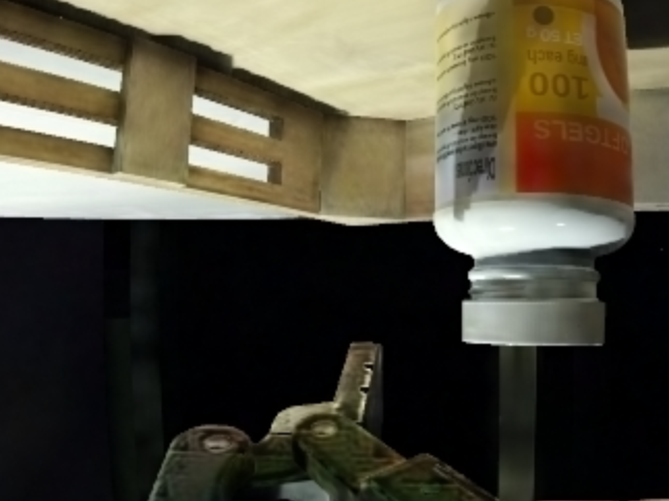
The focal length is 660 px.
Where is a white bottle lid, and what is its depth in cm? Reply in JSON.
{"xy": [562, 319], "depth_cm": 16.0}
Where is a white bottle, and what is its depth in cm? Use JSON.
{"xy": [533, 42], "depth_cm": 15.0}
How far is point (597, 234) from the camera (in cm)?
15.7
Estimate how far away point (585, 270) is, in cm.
16.5
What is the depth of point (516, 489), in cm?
89.0
